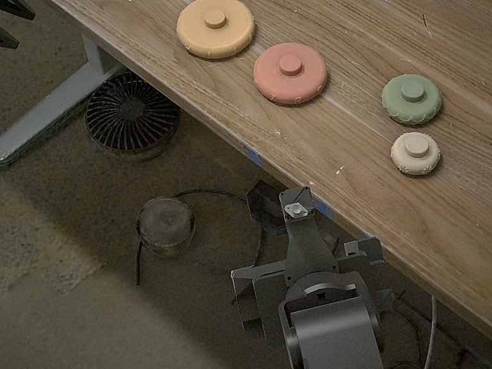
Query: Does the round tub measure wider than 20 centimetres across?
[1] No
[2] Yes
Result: 1
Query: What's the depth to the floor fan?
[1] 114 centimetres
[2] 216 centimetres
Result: 2
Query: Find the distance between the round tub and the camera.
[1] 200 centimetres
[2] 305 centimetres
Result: 1
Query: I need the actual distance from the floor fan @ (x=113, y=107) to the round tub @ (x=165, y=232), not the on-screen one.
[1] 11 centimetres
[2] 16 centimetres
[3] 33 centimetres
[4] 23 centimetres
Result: 3
